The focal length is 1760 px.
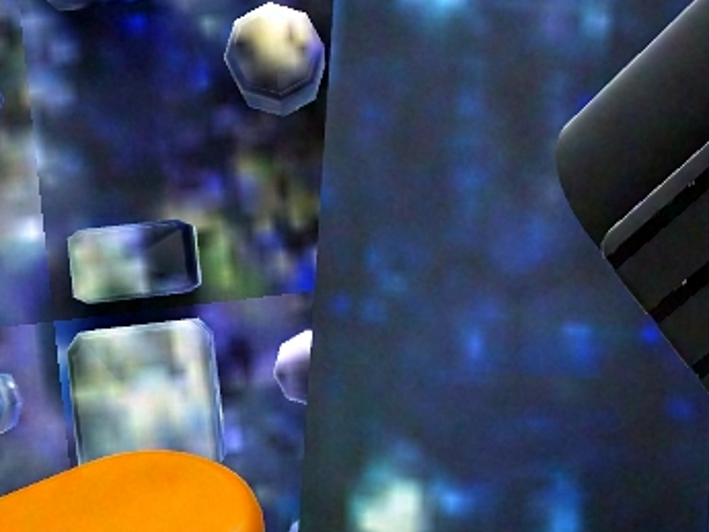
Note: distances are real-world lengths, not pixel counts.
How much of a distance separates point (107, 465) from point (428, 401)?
0.069 feet

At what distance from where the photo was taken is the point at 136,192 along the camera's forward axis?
15.1 cm

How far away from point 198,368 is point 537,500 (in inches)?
1.40

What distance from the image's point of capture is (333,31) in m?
0.12

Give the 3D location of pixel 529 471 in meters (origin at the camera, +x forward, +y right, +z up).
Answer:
(0.116, 0.012, -0.014)

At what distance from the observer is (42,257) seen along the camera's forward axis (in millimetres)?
151

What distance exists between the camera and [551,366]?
11.6 cm

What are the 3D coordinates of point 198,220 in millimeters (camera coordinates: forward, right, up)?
(151, -13, 4)

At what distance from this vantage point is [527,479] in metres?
0.12

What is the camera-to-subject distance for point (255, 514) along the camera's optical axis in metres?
0.11

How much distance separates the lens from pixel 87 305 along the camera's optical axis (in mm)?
151

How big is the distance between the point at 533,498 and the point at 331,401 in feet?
0.05

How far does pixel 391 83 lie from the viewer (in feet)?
0.38

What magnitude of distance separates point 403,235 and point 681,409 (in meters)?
0.02

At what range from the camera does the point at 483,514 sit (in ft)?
0.38

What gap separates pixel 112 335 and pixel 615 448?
0.146 ft

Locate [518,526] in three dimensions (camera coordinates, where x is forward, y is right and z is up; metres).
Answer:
(0.116, 0.011, -0.017)
